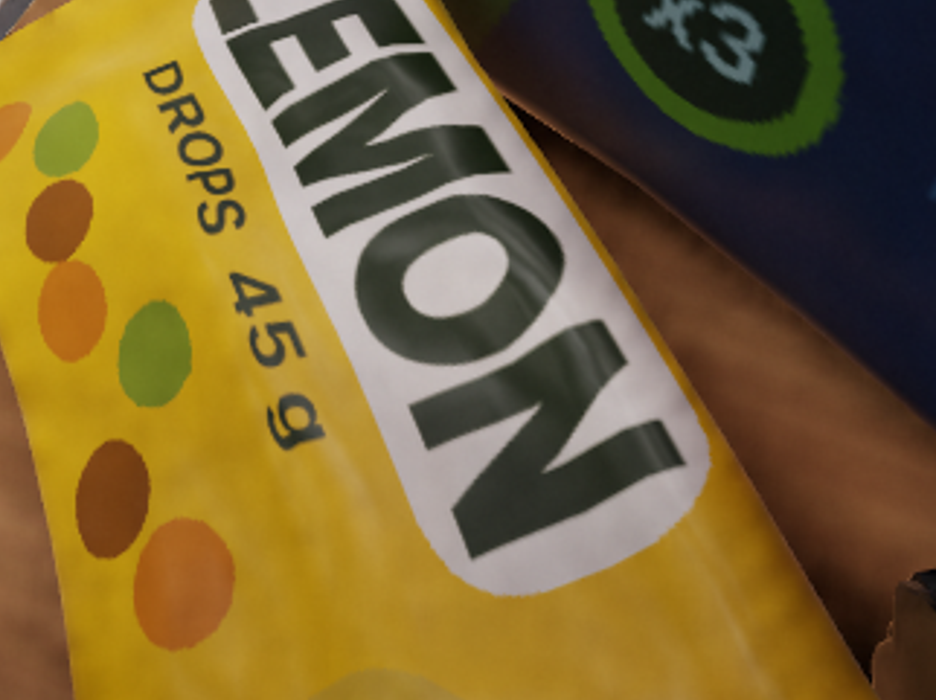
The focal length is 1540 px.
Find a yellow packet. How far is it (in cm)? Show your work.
Pixel: (245, 329)
Edge pixels: (67, 639), (633, 292)
Span in the image = sqrt((633 - 67)^2 + (639 - 292)^2) = 664 px
Physical span ≈ 4.7 cm
Depth = focal length * physical span / span in the image = 1540 * 4.7 / 664 = 10.9 cm
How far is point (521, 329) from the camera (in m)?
0.107
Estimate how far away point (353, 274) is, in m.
0.112
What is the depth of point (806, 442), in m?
0.137
